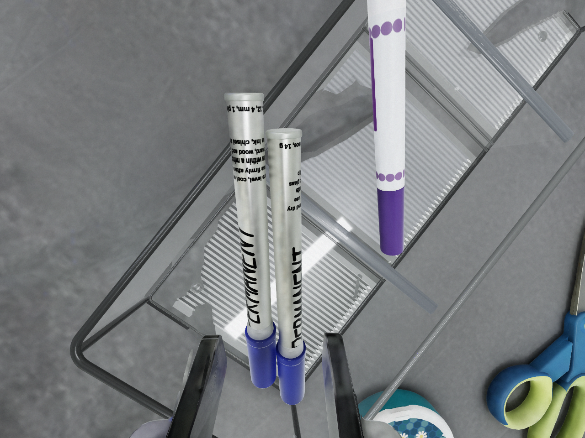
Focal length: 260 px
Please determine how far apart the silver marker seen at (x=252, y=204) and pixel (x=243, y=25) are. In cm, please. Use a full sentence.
Pixel (x=243, y=25) lies at a distance from the silver marker seen at (x=252, y=204) of about 12.0 centimetres.
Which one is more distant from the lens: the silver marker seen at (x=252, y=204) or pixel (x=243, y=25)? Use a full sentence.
For the silver marker seen at (x=252, y=204) versus pixel (x=243, y=25), the deeper object is pixel (x=243, y=25).
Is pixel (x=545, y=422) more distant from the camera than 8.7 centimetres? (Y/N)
Y.
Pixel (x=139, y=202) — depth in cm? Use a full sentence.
From the look of it, pixel (x=139, y=202) is 15.4 centimetres from the camera.
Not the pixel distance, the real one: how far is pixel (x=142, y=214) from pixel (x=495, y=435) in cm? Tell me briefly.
Pixel (x=142, y=214) and pixel (x=495, y=435) sit about 30.5 centimetres from each other.
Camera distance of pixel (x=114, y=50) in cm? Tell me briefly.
Pixel (x=114, y=50) lies at roughly 14.5 centimetres from the camera.
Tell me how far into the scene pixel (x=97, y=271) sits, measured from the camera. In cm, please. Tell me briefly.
In camera coordinates, pixel (x=97, y=271) has a depth of 15.5 centimetres.
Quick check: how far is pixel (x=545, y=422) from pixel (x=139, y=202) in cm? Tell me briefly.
Between pixel (x=545, y=422) and pixel (x=139, y=202), the distance is 32.6 centimetres.
